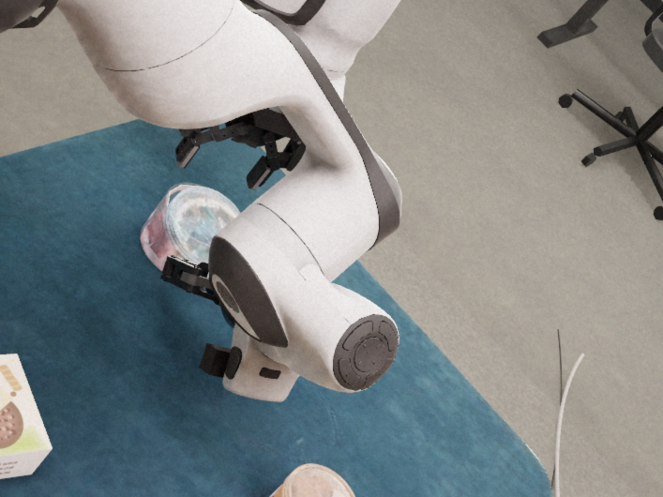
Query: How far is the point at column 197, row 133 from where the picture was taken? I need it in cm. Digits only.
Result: 117.9
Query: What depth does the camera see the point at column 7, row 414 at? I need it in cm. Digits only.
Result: 94.0
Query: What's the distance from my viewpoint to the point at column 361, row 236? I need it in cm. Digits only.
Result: 92.3
